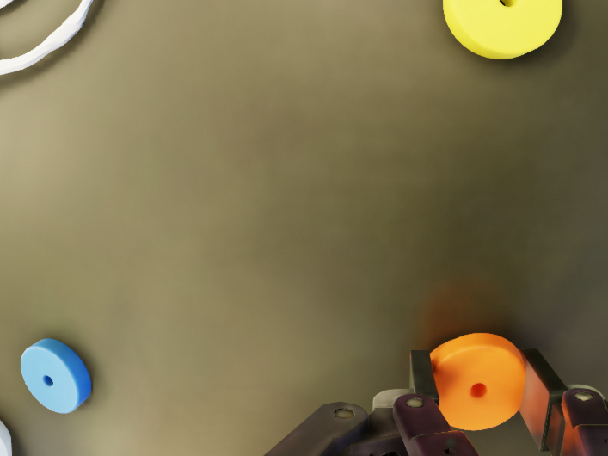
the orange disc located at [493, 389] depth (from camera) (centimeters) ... 14
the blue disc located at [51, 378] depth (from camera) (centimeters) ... 20
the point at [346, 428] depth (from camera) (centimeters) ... 11
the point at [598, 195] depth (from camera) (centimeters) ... 14
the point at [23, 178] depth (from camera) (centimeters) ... 18
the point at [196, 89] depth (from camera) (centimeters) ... 16
